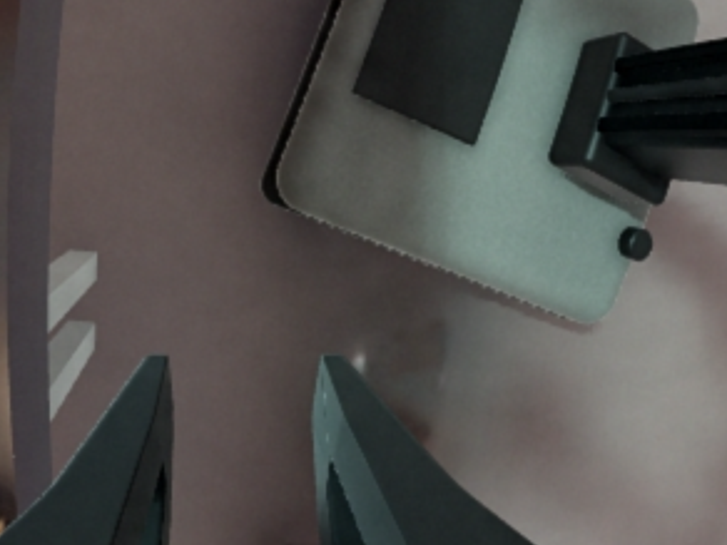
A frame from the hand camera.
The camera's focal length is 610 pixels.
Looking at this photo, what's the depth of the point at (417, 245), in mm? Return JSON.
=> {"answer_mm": 681}
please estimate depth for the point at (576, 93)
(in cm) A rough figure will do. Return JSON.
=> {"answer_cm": 66}
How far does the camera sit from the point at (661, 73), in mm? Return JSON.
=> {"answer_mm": 537}
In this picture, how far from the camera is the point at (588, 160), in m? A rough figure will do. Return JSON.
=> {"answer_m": 0.61}
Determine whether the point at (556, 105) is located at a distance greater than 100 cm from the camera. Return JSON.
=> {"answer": false}
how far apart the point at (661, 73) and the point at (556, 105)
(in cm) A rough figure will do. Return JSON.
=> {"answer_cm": 16}
